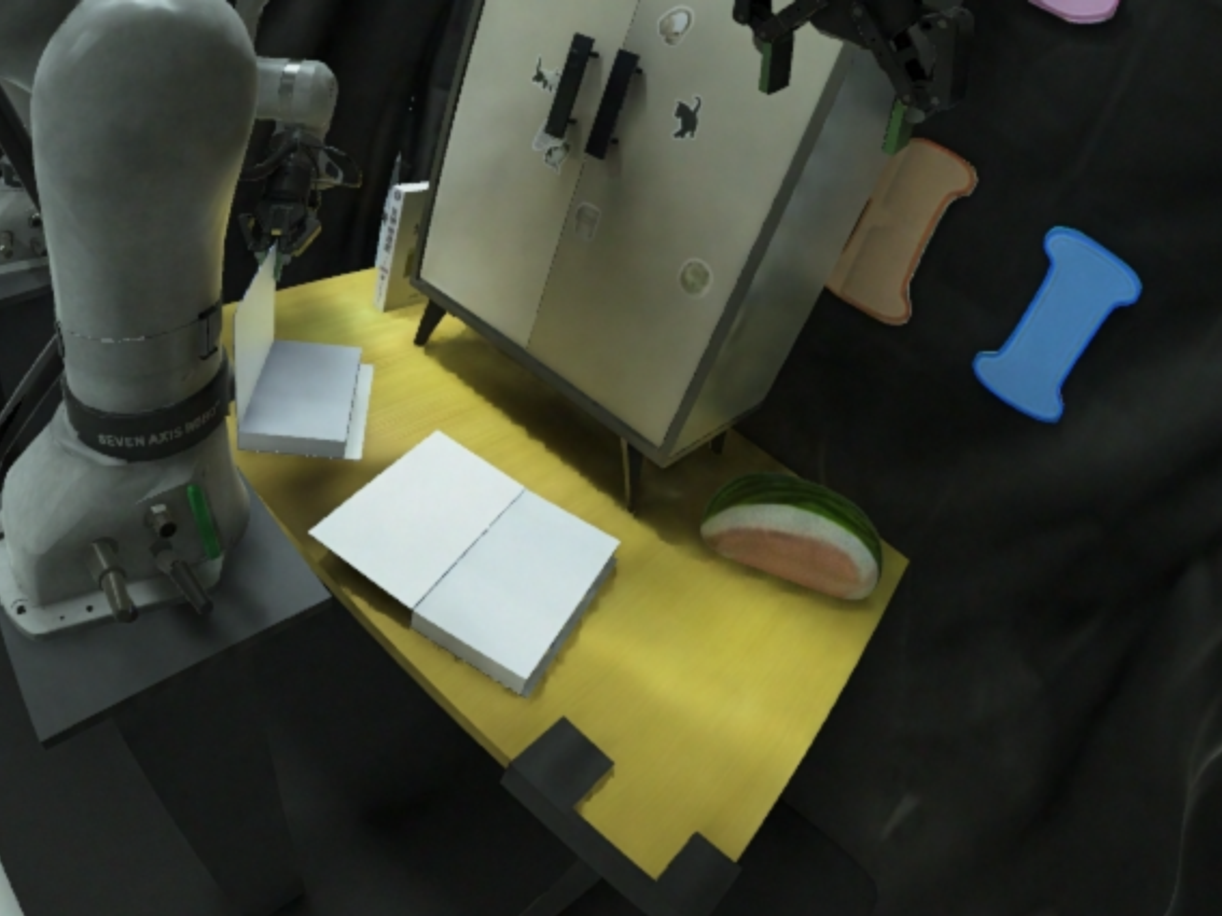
### Find the depth of the open book at column 498, row 608. Roughly is fine. Tell me briefly.
Estimated at 0.75 m.

### Quick check: width of the halved watermelon? Roughly is fine. Tell me briefly.
I'd estimate 0.15 m.

### How far from the camera would you say the halved watermelon is? Roughly is fine. Tell me briefly.
That's 0.93 m.

### Measure the width of the open book at column 498, row 608 from the image. Roughly is fine. Tell me briefly.
I'd say 0.31 m.

